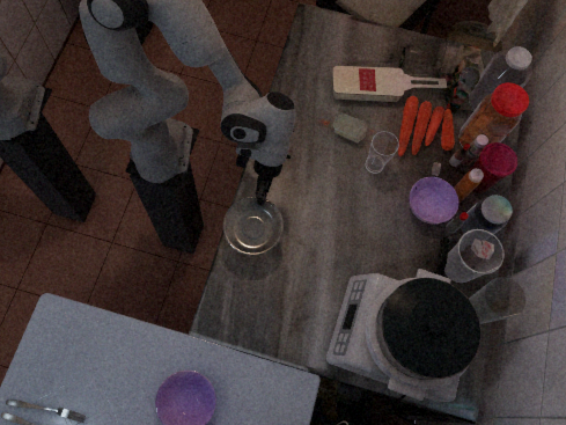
1. What is the depth value of the white kitchen utensil seen at (387, 82)?
[a] 2.57 metres [b] 1.78 metres [c] 3.71 metres [d] 1.23 metres
[b] 1.78 metres
2. What is the depth value of the orange carrot seen at (413, 103)?
[a] 0.98 metres [b] 1.77 metres
[b] 1.77 metres
3. What is the depth value of the spot at pixel (37, 168)?
[a] 5.83 metres [b] 10.31 metres [c] 3.30 metres [d] 1.87 metres
[d] 1.87 metres
4. What is the depth value of the dining chair seen at (406, 8)?
[a] 3.80 metres [b] 1.43 metres [c] 2.33 metres
[c] 2.33 metres
5. What is the depth value of the silver metal plate seen at (245, 227)?
[a] 2.81 metres [b] 1.56 metres
[b] 1.56 metres
6. What is the depth value of the spot at pixel (163, 402)?
[a] 0.86 metres [b] 1.42 metres
[b] 1.42 metres
7. In this image, is the purple bowl seen at (182, 395) over 4 metres away from the camera?
[a] Yes [b] No
[b] No
8. How far apart, point to point, are the spot at pixel (512, 412) and the purple bowl seen at (182, 395)?
[a] 0.42 metres [b] 0.20 metres [c] 0.85 metres
[c] 0.85 metres
